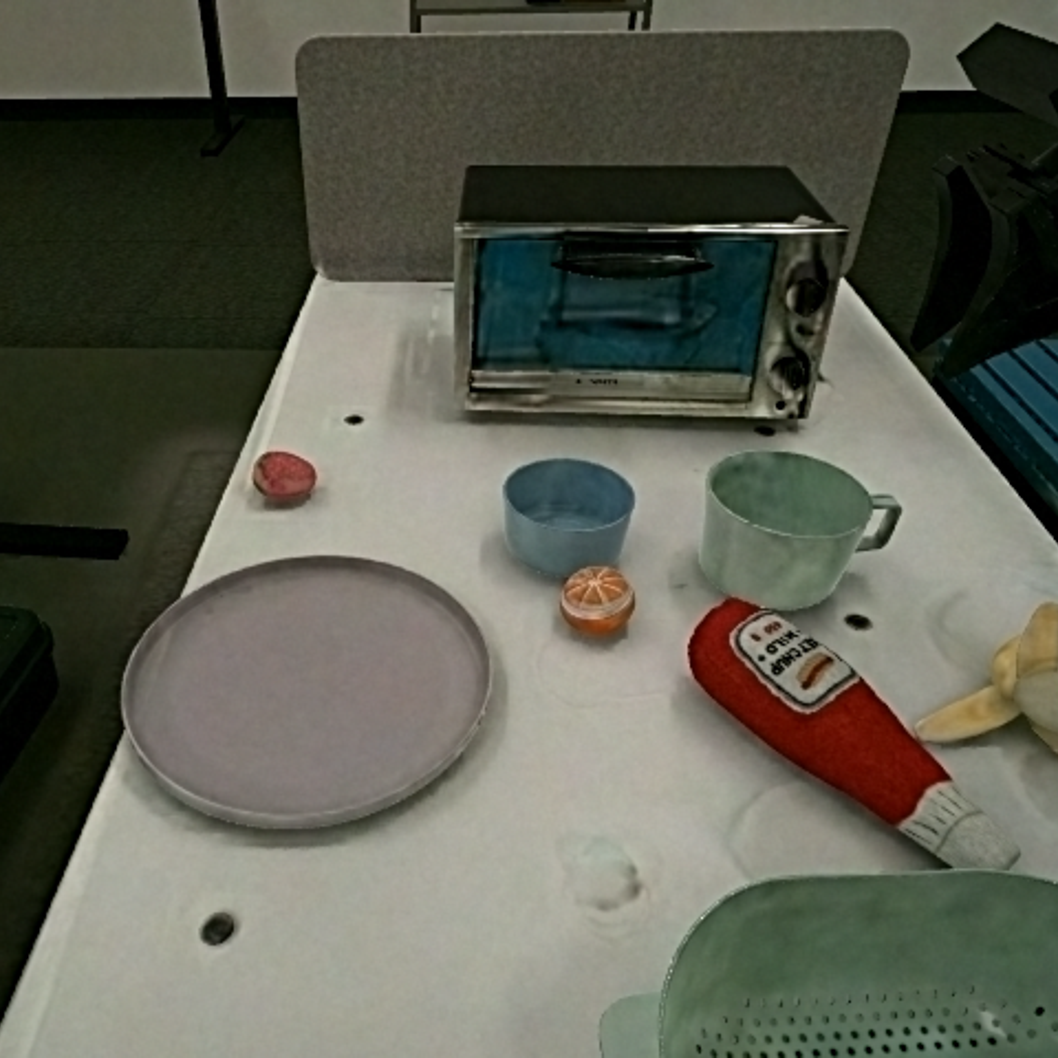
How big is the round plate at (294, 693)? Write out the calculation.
Real size ≈ 27.4 cm
Opposite edges: (121, 692), (491, 692)
Size in the image = 491 − 121 = 370 px
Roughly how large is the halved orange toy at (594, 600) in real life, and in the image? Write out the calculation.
Real size ≈ 5.7 cm
Opposite edges: (559, 600), (634, 600)
Size in the image = 634 − 559 = 75 px
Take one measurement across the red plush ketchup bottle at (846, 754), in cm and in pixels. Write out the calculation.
Real size ≈ 6.2 cm
Opposite edges: (824, 782), (887, 706)
Size in the image = √((887 − 824)² + (782 − 706)²) = 99 px
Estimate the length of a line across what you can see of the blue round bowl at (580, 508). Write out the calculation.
Real size ≈ 10.3 cm
Opposite edges: (505, 517), (629, 517)
Size in the image = 629 − 505 = 124 px
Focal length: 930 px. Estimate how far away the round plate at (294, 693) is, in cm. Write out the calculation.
Distance from the camera = focal length × real size ÷ size in the image = 930 × 27.4 ÷ 370 = 68.9 cm
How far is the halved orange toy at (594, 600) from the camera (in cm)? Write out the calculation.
Distance from the camera = focal length × real size ÷ size in the image = 930 × 5.7 ÷ 75 = 70.7 cm
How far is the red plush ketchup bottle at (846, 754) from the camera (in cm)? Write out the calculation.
Distance from the camera = focal length × real size ÷ size in the image = 930 × 6.2 ÷ 99 = 58.2 cm
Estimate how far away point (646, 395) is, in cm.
98.1
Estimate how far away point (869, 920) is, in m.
0.468
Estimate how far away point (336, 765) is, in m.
0.633
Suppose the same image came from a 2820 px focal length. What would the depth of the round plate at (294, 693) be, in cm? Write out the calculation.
Distance from the camera = focal length × real size ÷ size in the image = 2820 × 27.4 ÷ 370 = 208.8 cm
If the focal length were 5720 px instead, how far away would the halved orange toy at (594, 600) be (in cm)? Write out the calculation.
Distance from the camera = focal length × real size ÷ size in the image = 5720 × 5.7 ÷ 75 = 434.7 cm
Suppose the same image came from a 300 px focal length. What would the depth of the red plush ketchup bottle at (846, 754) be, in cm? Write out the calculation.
Distance from the camera = focal length × real size ÷ size in the image = 300 × 6.2 ÷ 99 = 18.8 cm
